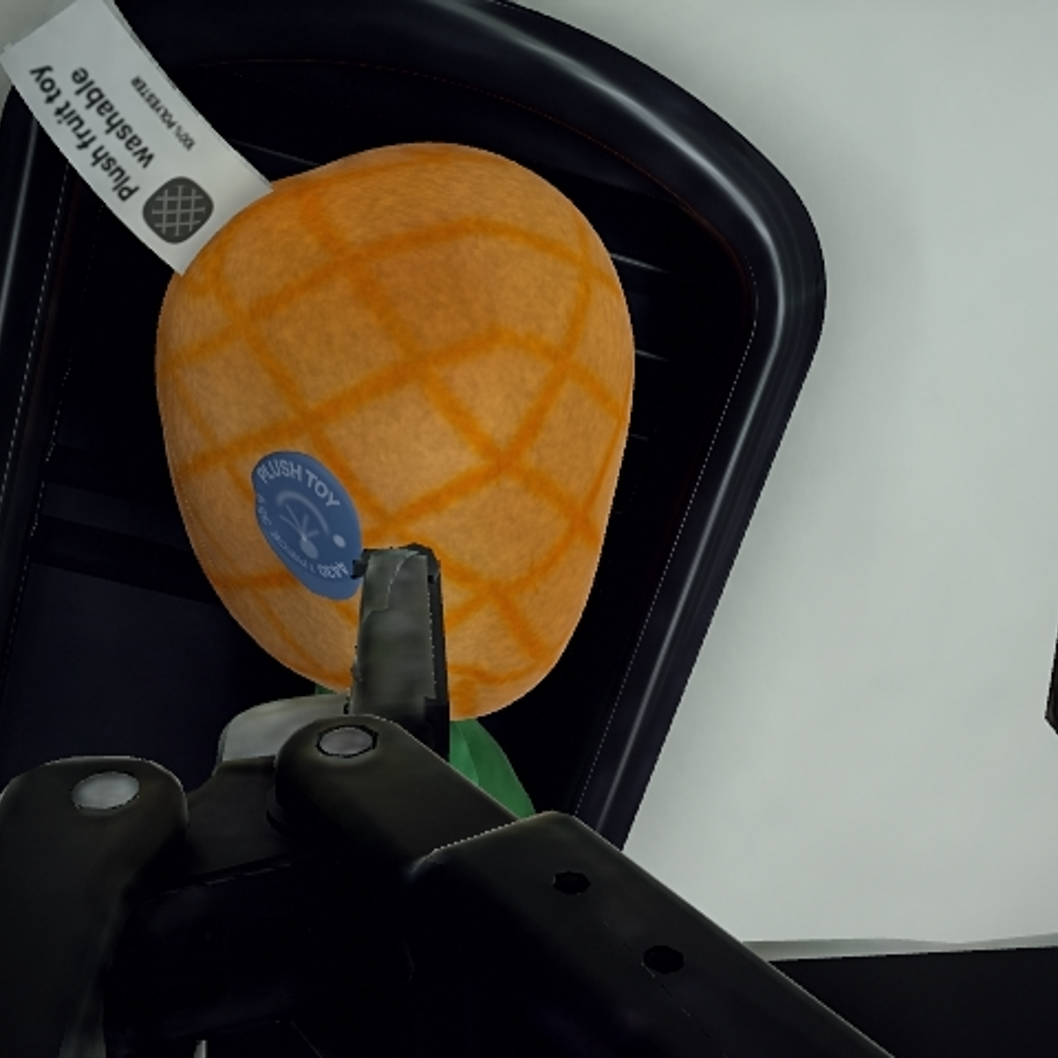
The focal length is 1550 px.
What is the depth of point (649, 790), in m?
0.36
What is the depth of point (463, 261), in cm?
23.4
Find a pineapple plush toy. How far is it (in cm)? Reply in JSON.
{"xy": [391, 378], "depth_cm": 23.0}
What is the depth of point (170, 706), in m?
0.34
